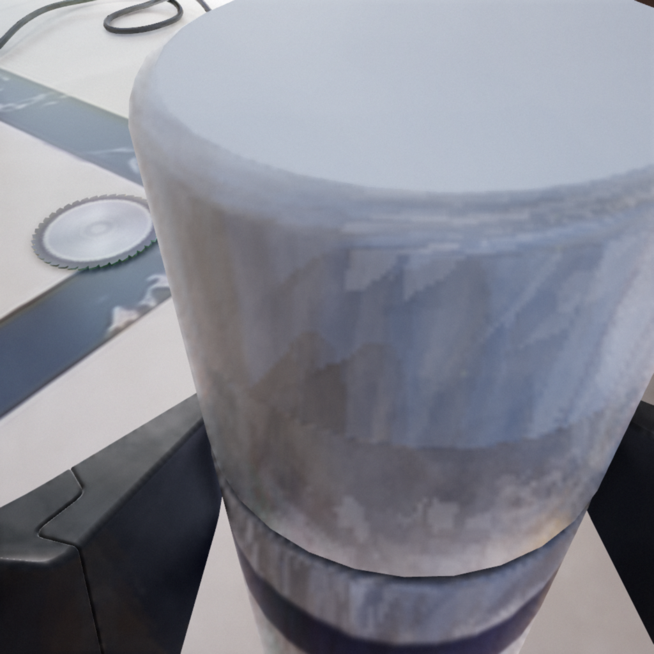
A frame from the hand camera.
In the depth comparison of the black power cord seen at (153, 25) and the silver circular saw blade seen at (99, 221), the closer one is the silver circular saw blade.
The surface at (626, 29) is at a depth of 6.2 centimeters.
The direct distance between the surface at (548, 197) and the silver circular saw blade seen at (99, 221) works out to 55.6 centimeters.
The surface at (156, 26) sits 88.9 centimeters from the camera.
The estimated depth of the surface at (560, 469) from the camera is 6.2 centimeters.
